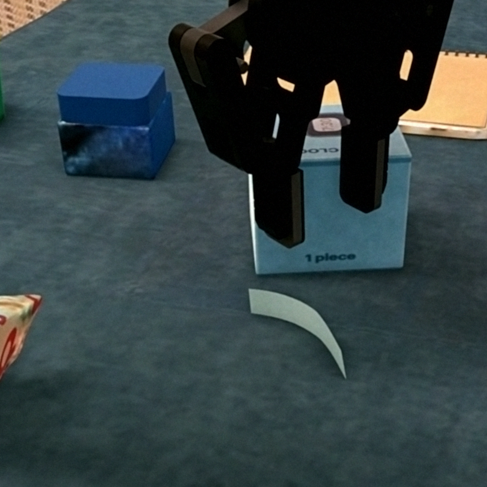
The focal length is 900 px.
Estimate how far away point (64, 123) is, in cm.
57.5
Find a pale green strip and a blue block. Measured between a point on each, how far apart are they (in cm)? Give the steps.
Pale green strip: pixel (260, 306), depth ≈ 46.5 cm
Blue block: pixel (95, 107), depth ≈ 56.6 cm
Gap across the image ≈ 16.6 cm
Depth gap = 56.6 − 46.5 = 10.1 cm
Straight-line distance = √(gap across the image² + depth gap²) = √(16.6² + 10.1²) = 19.4 cm
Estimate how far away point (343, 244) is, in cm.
49.1
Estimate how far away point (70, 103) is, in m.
0.567
